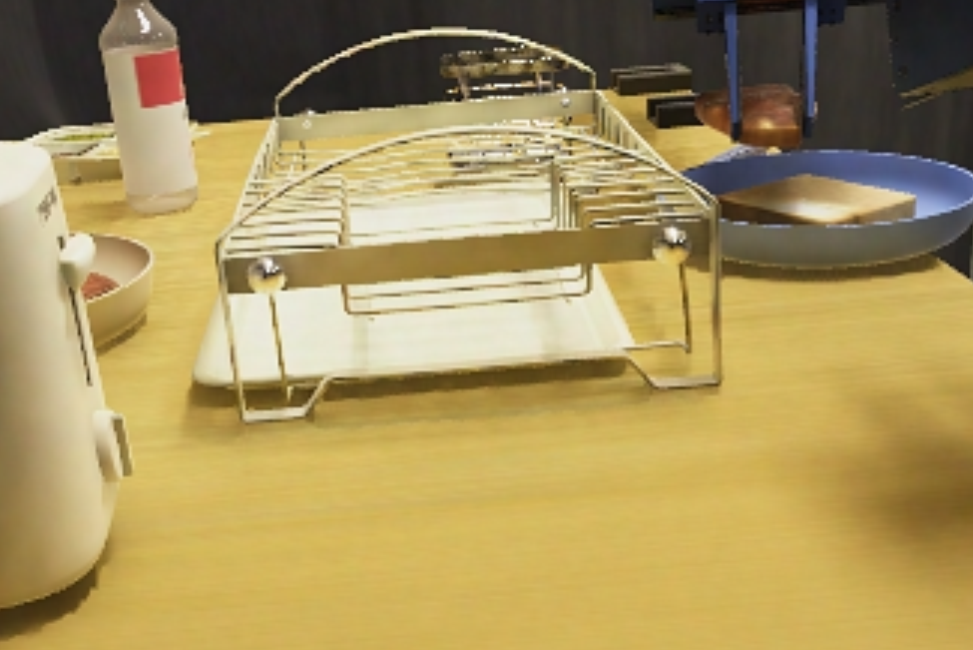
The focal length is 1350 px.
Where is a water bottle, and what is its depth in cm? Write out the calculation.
Location: (172, 181)
Edge pixels: (111, 104), (185, 93)
Apparent size = sqrt((185 - 111)^2 + (104 - 93)^2) = 75 px
Physical size ≈ 6.0 cm
Depth = focal length * physical size / apparent size = 1350 * 6.0 / 75 = 108.0 cm
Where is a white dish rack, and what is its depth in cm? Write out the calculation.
Location: (573, 241)
Edge pixels: (219, 236), (712, 197)
Apparent size = sqrt((712 - 219)^2 + (236 - 197)^2) = 495 px
Physical size ≈ 26.4 cm
Depth = focal length * physical size / apparent size = 1350 * 26.4 / 495 = 72.0 cm
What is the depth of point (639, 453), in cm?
62.5
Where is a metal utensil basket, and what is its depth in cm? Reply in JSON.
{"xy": [444, 70], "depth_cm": 107.6}
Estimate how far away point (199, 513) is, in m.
0.60
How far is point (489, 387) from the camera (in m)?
0.71
